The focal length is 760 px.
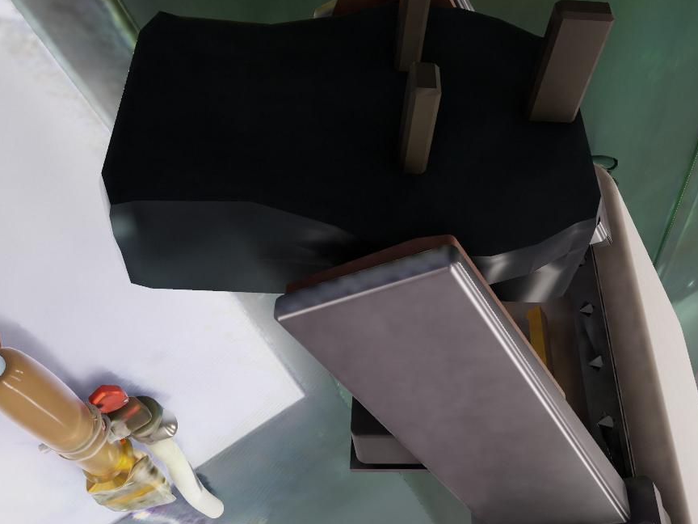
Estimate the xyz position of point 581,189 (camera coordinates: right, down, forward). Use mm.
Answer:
(34, -10, 109)

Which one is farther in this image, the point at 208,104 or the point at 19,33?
the point at 19,33

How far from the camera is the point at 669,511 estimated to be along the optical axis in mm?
153

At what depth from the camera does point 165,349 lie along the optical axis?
46.2cm

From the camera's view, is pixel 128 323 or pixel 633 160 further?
pixel 633 160

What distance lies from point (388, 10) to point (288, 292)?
5.7 centimetres

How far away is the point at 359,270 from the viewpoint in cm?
9.9

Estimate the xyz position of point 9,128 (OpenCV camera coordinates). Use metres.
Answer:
(-0.130, -0.051, 0.293)

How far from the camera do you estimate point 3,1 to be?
256 mm

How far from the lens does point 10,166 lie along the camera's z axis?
1.002ft

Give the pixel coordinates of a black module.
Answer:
[240, 159]

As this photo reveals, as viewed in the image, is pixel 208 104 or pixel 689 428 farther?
pixel 689 428

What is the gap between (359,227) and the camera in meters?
0.103

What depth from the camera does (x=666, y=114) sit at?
63.5 centimetres

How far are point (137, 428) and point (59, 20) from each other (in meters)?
0.271

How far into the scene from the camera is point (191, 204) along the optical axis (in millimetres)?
105

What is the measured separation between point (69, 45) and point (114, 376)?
0.751ft

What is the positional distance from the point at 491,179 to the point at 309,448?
2.121ft
